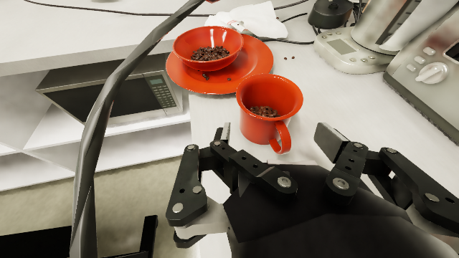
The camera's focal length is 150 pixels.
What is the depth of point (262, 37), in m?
0.454
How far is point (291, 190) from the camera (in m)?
0.069
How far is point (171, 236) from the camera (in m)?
0.952
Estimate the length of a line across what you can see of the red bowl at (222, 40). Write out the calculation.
True size ≈ 15.2 cm
Edge pixels: (173, 48), (241, 48)
Size in the image = 241 - 173 = 68 px
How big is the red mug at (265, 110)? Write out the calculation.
True size ≈ 11.0 cm
Edge pixels: (257, 143), (275, 74)
Size in the image = √((275 - 257)² + (143 - 74)²) = 71 px
